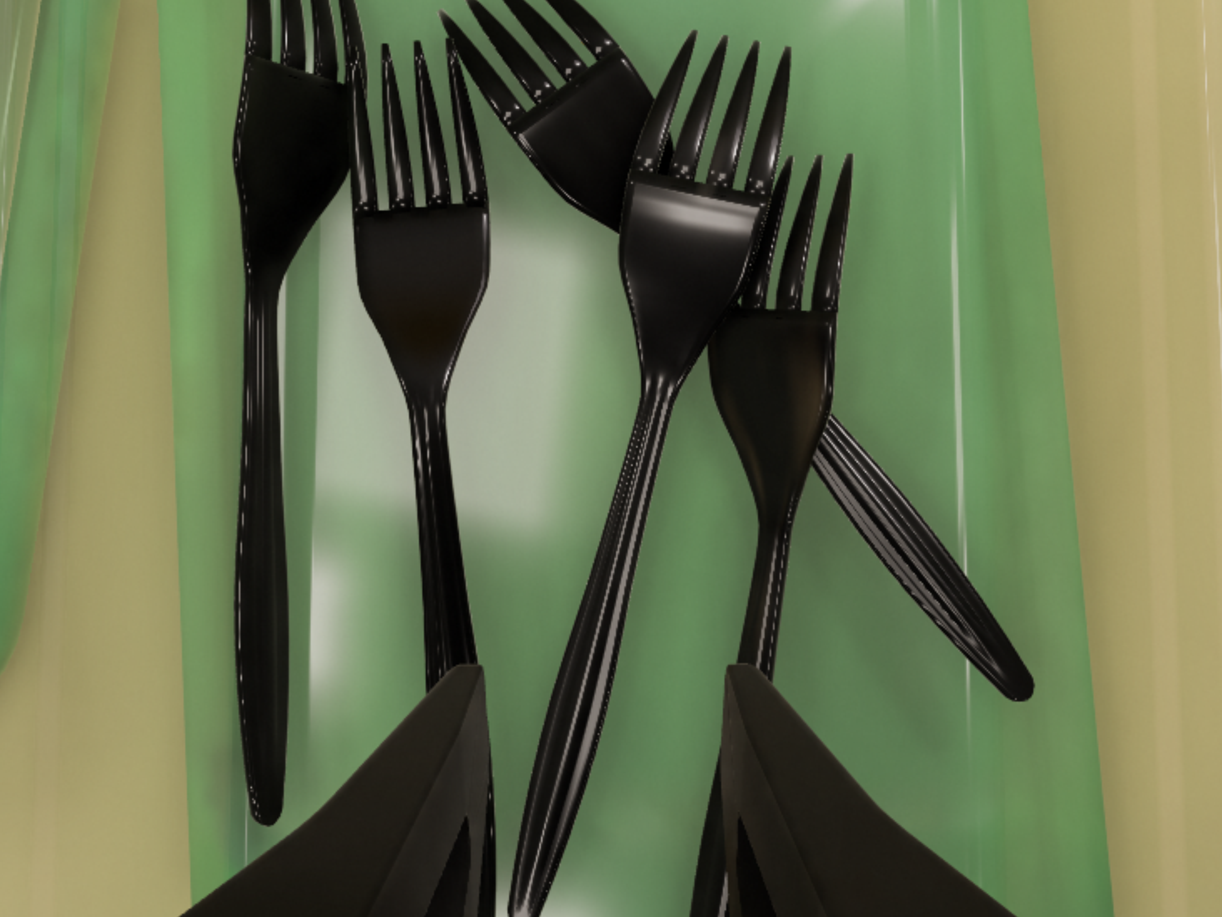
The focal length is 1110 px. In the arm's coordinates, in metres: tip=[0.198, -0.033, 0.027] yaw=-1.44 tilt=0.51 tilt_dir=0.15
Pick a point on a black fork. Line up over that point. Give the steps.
Black fork: at (683, 233)
Where the gripper would land: (613, 616)
Offset right in the image: about 0.011 m
Offset up in the image: about 0.062 m
Image right, in the arm's axes = (cos(yaw), sin(yaw)) = (cos(-1.44), sin(-1.44)) = (0.130, -0.991)
Image up, in the arm's axes = (-sin(yaw), cos(yaw)) = (0.991, 0.130)
Move = offset right * image right + offset up * image up = 0.011 * (0.130, -0.991) + 0.062 * (0.991, 0.130) = (0.063, -0.003) m
Target = tip + move = (0.198, -0.033) + (0.063, -0.003) = (0.261, -0.036) m
Length of the move = sqrt(0.063^2 + (-0.003)^2) = 0.063 m
Lined up before moving (within 0.02 m)? 0.063 >= 0.02, so no
